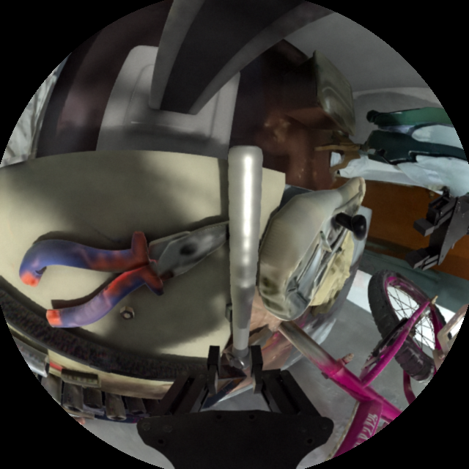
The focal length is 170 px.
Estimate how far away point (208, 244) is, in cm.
10.3
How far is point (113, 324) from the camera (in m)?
0.10
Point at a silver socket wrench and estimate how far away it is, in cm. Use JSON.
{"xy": [247, 172], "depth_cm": 7.3}
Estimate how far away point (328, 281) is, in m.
0.23
